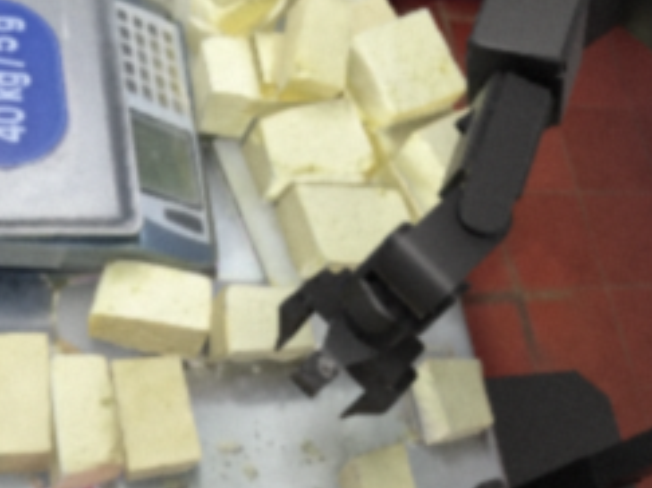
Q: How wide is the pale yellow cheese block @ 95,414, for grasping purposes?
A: approx. 5.8 centimetres
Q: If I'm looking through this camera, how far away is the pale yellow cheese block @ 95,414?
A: approx. 86.1 centimetres
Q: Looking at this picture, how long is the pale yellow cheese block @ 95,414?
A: approx. 12.2 centimetres
